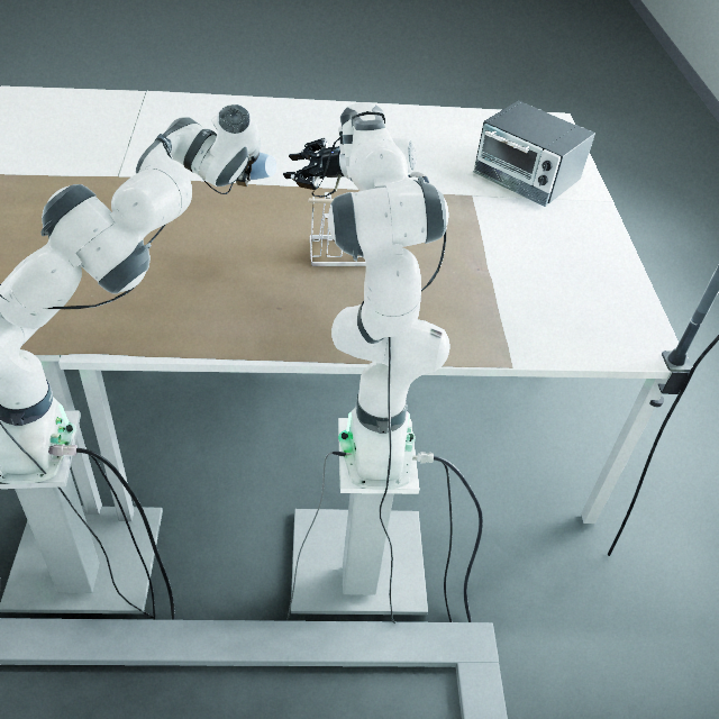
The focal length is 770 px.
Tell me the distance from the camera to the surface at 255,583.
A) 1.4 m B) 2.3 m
B
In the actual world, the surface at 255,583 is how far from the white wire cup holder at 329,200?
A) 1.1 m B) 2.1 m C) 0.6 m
A
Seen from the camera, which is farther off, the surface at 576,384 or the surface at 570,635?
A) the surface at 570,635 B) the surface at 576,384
B
